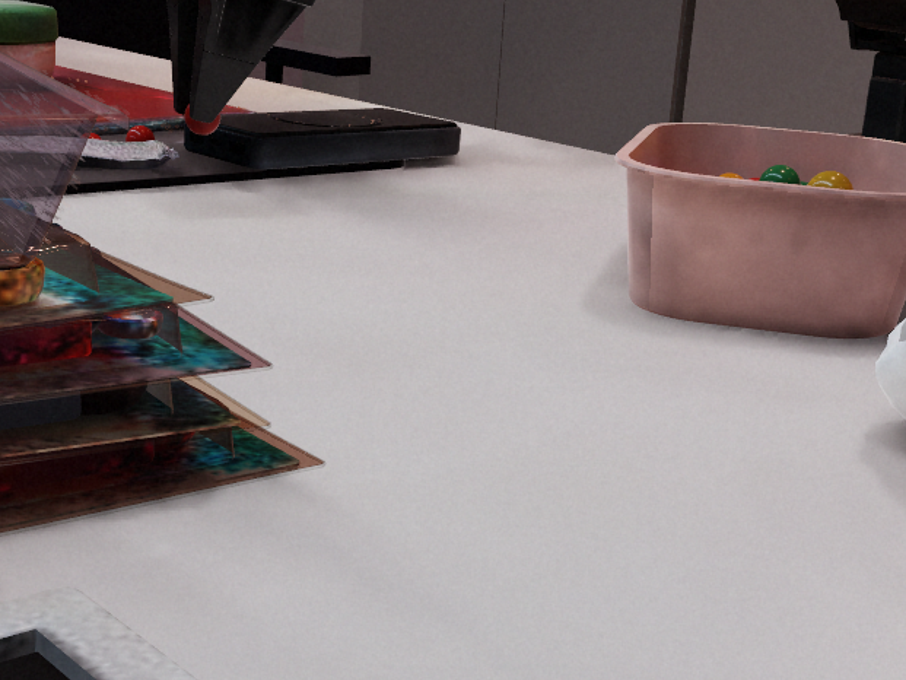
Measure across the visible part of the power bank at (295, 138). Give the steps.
Real size ≈ 15.2 cm
Edge pixels: (184, 145), (460, 130)
Size in pixels = √((460 − 184)² + (145 − 130)²) = 276 px
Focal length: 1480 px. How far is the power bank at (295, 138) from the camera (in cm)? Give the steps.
Distance = focal length × real size / size in pixels = 1480 × 15.2 / 276 = 81.5 cm
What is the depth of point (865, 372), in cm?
47.4
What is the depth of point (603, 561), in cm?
32.1
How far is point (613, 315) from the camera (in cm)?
52.4
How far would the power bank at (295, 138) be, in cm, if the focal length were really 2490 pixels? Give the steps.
Distance = focal length × real size / size in pixels = 2490 × 15.2 / 276 = 137.1 cm
